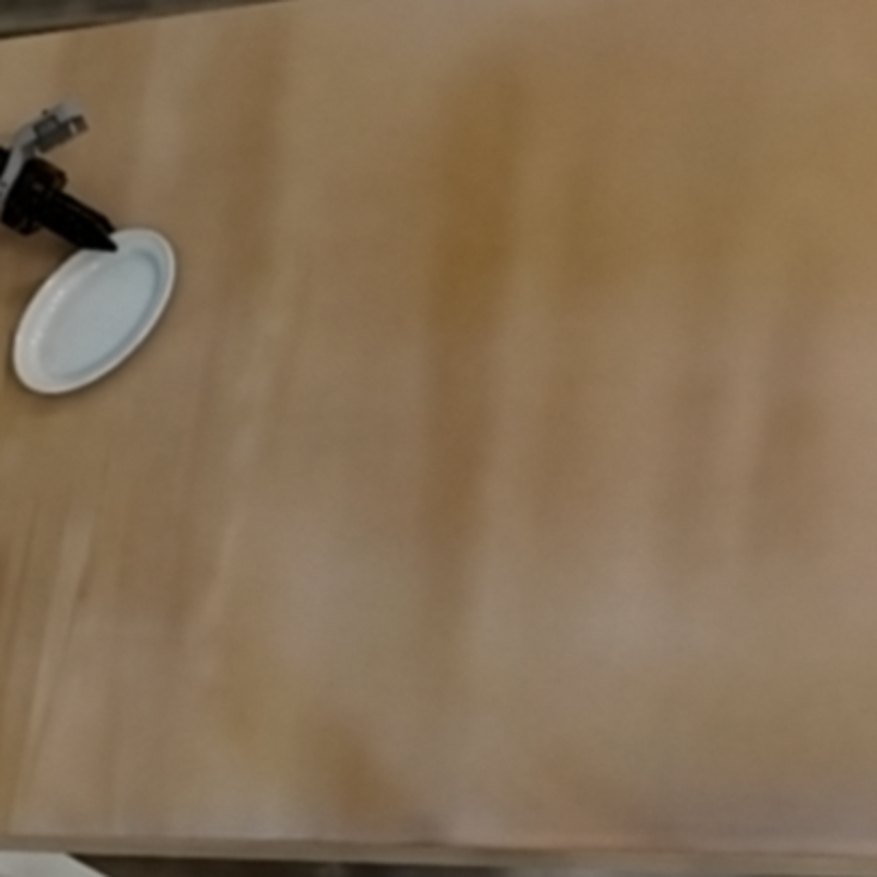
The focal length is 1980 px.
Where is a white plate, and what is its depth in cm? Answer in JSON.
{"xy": [83, 331], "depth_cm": 176.3}
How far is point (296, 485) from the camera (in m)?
1.637
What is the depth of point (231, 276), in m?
1.735
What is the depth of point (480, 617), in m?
1.536
